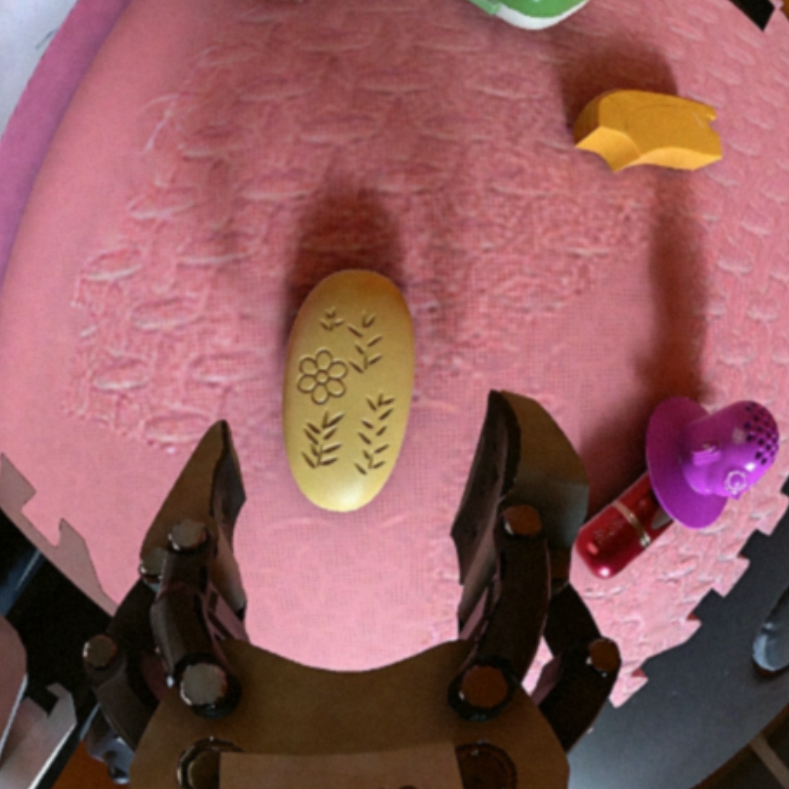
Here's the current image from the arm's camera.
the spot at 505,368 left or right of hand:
right
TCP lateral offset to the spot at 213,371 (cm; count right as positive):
-5.2
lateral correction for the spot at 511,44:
right
